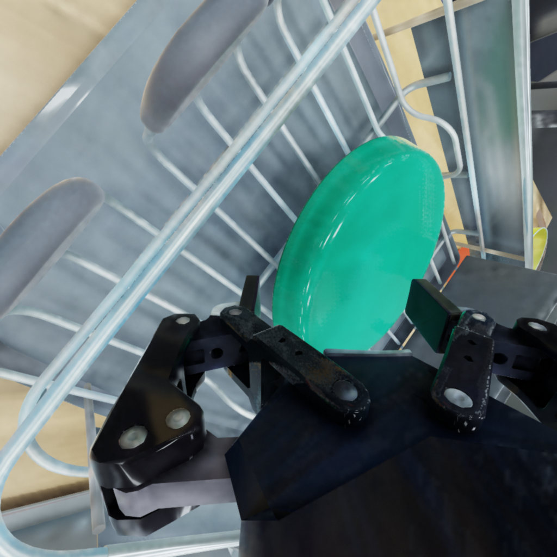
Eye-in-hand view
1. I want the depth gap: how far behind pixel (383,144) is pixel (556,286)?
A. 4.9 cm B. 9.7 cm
B.
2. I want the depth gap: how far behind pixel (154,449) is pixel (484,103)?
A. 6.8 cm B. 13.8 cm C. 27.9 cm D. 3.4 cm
B.
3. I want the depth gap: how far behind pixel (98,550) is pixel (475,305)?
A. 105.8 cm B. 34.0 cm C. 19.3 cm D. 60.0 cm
C.
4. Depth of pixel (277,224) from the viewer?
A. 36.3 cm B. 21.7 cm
B.
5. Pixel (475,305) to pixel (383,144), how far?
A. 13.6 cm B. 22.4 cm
B.
